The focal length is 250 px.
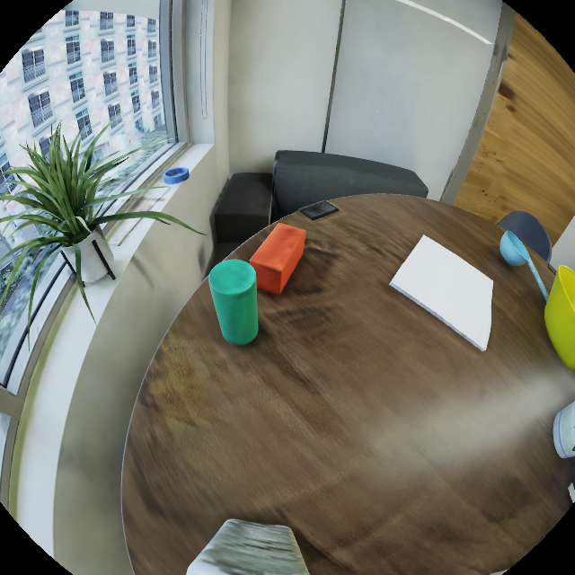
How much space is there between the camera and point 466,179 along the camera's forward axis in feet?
4.461

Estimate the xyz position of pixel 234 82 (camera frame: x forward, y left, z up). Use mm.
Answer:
(1011, 290, 1132)

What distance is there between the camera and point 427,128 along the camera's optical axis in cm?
114.0

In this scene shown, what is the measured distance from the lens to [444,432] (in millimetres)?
138

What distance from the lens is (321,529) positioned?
0.321 feet

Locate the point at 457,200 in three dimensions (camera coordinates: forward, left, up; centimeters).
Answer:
(151.1, -131.3, 66.9)

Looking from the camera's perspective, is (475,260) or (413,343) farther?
(475,260)

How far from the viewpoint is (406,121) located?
3.709 feet

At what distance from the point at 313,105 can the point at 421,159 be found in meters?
0.783

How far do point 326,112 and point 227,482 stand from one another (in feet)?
5.084

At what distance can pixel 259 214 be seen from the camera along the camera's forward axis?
112.0 centimetres

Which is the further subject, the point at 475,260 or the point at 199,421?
the point at 475,260

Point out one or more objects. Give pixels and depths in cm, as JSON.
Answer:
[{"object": "red block", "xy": [286, 254], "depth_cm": 20.2}, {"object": "blue tape roll", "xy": [168, 174], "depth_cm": 76.9}, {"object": "light blue scoop", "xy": [508, 241], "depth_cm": 26.5}, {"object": "white slab", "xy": [452, 287], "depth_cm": 23.2}, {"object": "green cylinder block", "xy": [224, 278], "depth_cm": 14.0}, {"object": "potted plant", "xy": [80, 237], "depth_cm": 35.0}]

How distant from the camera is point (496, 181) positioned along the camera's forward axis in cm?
131.1

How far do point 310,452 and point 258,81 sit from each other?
5.002 ft

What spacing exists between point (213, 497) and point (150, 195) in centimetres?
83.3

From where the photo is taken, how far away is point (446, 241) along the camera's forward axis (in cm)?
29.7
